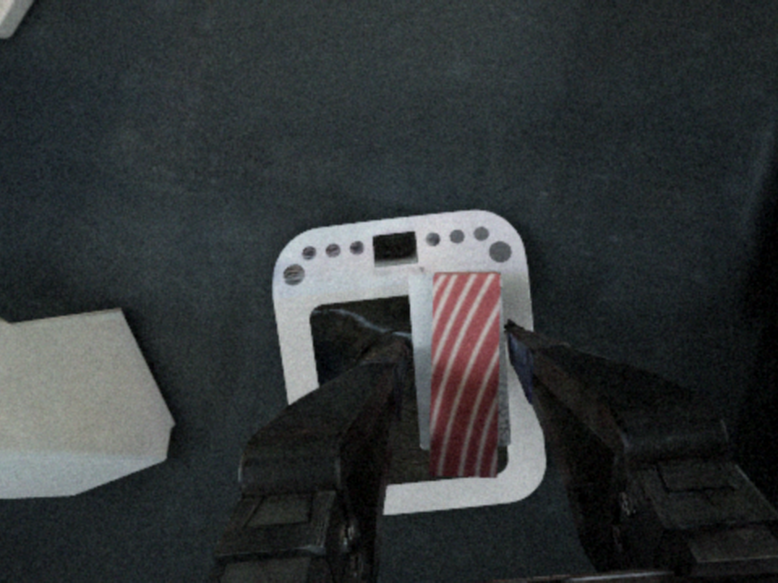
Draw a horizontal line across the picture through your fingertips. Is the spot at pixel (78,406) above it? no
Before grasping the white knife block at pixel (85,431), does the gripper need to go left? yes
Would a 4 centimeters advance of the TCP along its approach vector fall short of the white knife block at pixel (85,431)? no
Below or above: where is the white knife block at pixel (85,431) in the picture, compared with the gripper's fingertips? below
